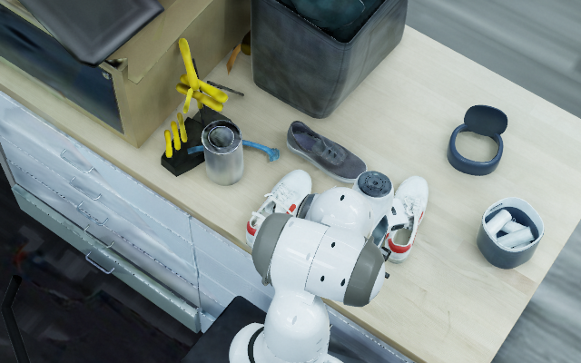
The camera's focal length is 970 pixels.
**Question:** Roughly how far is the dark blue round container near (513,206) from the drawer near (151,224) in the actual scene?
**Answer:** Approximately 3.2 feet

**Question:** Distance of the dark blue round container near (513,206) from the lens?
**Answer:** Approximately 7.6 feet

**Question:** Give me the depth of the drawer near (151,224).
**Answer:** Approximately 8.6 feet

**Question:** What's the camera's distance to point (201,103)?
**Answer:** Approximately 7.7 feet

**Question:** depth of point (354,226)
**Answer:** Approximately 5.2 feet

**Question:** Guess how far point (221,310) is from the lens.
**Answer:** Approximately 9.2 feet

**Question:** What is the distance between point (553,356) and point (354,226), measured point to point?
**Answer:** Approximately 5.8 feet

**Question:** How far from the camera would you say point (421,199) is?
**Answer:** Approximately 7.7 feet

